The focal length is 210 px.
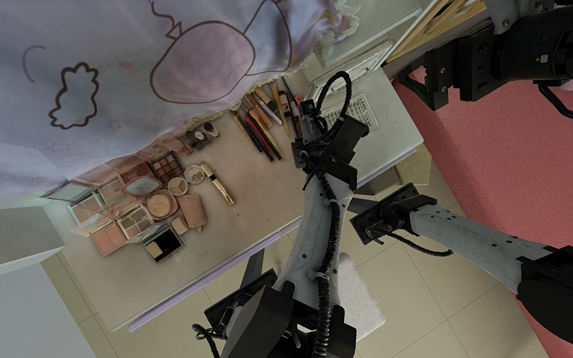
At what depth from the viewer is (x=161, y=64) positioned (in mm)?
302

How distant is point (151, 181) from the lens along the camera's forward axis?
1.731 ft

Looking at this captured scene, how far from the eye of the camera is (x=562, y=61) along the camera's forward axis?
0.17 metres

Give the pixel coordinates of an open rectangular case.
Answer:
[167,241]

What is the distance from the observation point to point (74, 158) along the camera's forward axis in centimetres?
35.4

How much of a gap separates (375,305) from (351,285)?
13.1cm

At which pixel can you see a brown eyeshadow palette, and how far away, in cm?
(168,172), 56.0 cm

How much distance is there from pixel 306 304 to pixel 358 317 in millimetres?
865

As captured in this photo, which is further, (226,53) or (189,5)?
(226,53)

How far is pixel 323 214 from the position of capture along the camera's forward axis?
0.26 meters

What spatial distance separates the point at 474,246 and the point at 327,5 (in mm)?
444

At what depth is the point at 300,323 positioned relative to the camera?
0.21 metres

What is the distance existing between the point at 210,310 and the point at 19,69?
1.889ft

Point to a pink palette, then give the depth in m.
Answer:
[101,238], 0.542 m

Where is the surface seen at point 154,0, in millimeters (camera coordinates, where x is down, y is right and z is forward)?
(-190, -140, 226)

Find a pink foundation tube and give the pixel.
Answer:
(196, 213)

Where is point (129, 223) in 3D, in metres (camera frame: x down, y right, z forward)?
(0.115, -0.406, 0.549)

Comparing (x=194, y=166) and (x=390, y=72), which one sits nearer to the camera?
(x=194, y=166)

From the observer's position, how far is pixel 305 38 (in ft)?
1.22

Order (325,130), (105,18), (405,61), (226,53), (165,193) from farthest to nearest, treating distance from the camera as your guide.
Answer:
(405,61)
(165,193)
(325,130)
(226,53)
(105,18)

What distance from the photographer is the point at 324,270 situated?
20.2 cm
